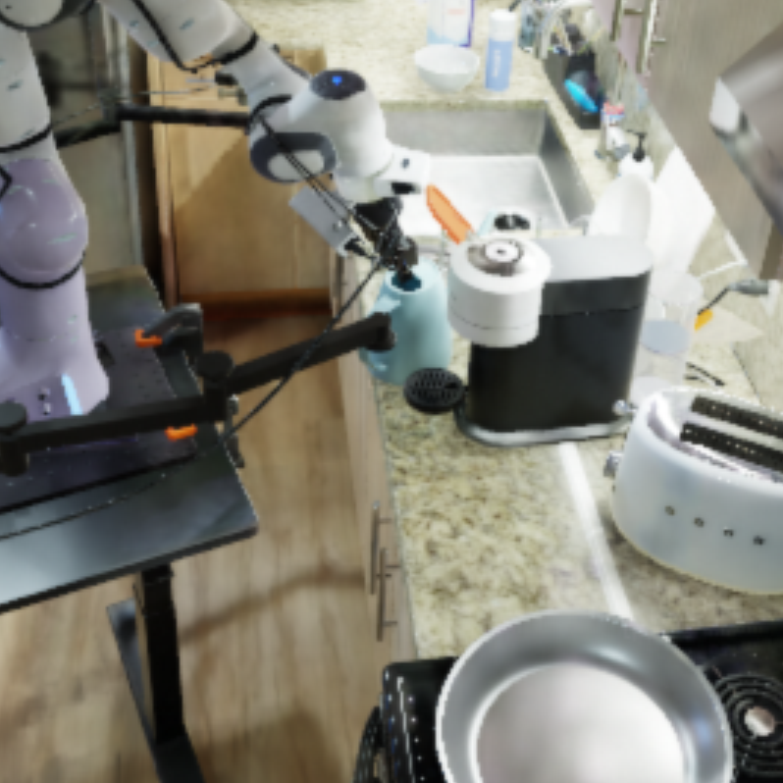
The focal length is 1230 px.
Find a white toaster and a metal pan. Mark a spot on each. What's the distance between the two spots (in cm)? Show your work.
White toaster: pixel (702, 466), depth ≈ 155.8 cm
Metal pan: pixel (634, 772), depth ≈ 132.3 cm
Difference across the image ≈ 30.2 cm
Depth difference = 155.8 - 132.3 = 23.5 cm
Straight-line distance = sqrt(difference across the image^2 + depth difference^2) = sqrt(30.2^2 + 23.5^2) = 38.3 cm
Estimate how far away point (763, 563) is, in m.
1.583
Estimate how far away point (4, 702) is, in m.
2.361
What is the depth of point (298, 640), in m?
2.540
